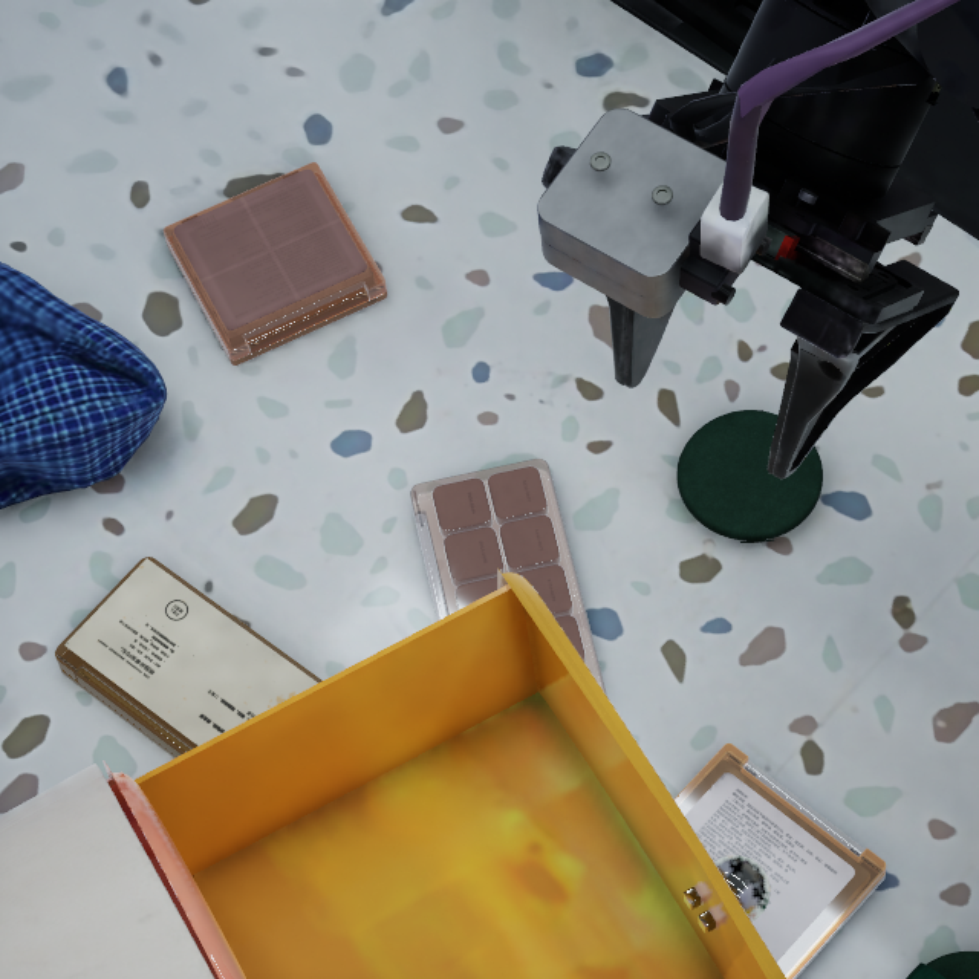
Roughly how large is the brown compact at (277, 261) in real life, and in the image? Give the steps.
Actual size ≈ 6.8 cm
Edge pixels: (195, 298), (354, 227)
Size in pixels = √((354 - 195)² + (298 - 227)²) = 174 px
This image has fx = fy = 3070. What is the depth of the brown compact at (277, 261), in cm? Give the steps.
Depth = focal length · actual size / size in pixels = 3070 · 6.8 / 174 = 120.0 cm
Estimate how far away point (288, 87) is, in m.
1.239
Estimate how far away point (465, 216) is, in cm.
120.3
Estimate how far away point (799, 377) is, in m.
0.913
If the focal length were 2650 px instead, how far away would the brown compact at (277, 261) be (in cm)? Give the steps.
Depth = focal length · actual size / size in pixels = 2650 · 6.8 / 174 = 103.6 cm
